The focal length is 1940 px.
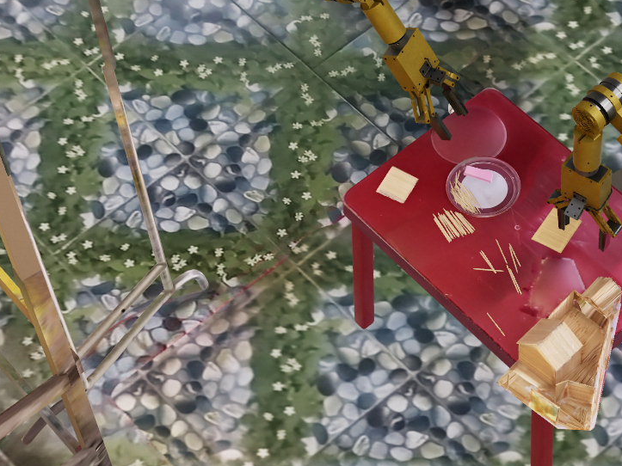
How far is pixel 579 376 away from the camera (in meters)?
3.65

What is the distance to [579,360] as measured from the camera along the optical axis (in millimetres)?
3655

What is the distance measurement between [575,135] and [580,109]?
0.06 metres

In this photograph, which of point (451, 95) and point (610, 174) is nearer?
point (610, 174)

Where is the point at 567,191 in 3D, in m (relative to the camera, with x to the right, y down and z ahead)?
(0.471, -0.077, 3.566)

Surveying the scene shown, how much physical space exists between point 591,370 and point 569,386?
85 mm

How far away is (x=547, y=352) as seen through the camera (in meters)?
3.58

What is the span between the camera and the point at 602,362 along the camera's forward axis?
3637mm

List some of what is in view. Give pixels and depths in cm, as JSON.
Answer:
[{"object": "wooden model house", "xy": [571, 367], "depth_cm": 364.4}, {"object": "clear round plastic dish", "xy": [487, 194], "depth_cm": 389.4}, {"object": "small square tan panel", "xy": [396, 181], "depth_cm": 392.4}]

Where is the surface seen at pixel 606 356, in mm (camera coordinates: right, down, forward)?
(556, 233, 3663)

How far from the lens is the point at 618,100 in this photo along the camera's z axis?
3.37 metres

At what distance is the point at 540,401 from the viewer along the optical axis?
3.57 metres

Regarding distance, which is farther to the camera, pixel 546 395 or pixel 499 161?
pixel 499 161

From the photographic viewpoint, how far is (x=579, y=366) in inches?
144.08

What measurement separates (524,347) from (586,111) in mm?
509

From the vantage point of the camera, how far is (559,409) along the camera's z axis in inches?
139.59

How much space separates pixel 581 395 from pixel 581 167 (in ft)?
1.44

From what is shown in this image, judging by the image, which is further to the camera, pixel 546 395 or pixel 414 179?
pixel 414 179
